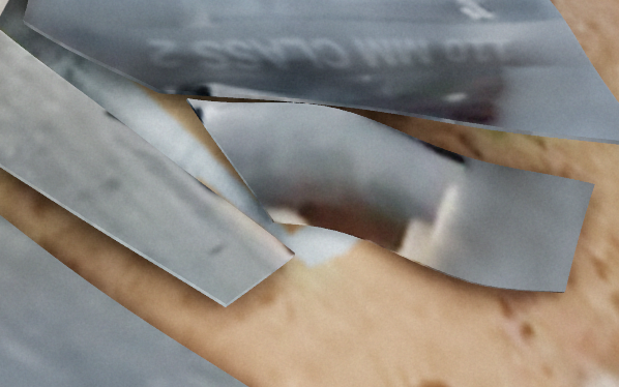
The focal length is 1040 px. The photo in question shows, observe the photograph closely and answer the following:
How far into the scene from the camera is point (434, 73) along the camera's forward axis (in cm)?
41.8

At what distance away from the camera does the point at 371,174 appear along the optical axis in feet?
1.37

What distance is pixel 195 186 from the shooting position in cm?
39.4

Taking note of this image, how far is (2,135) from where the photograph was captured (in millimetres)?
383

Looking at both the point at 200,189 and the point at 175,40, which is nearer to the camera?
the point at 200,189

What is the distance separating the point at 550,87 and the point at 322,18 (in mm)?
94

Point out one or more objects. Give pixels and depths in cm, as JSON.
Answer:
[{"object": "grey pipe shard", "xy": [61, 168], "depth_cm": 37.9}]

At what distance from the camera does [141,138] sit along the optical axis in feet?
1.32

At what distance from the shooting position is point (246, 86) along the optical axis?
42.4 cm

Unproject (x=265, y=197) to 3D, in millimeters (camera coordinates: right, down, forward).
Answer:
(-17, 1, 396)

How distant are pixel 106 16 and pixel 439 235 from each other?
158mm

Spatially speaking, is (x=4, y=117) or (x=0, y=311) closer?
(x=0, y=311)

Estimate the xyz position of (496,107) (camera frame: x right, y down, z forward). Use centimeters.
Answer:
(7.1, -3.3, 39.5)

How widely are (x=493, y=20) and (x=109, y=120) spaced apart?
17.3cm

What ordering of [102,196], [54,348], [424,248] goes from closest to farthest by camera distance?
[54,348] → [102,196] → [424,248]

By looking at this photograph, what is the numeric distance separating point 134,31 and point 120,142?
4.9 centimetres

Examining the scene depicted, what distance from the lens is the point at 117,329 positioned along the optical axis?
34.9 centimetres

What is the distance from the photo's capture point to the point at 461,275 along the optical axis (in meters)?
0.40
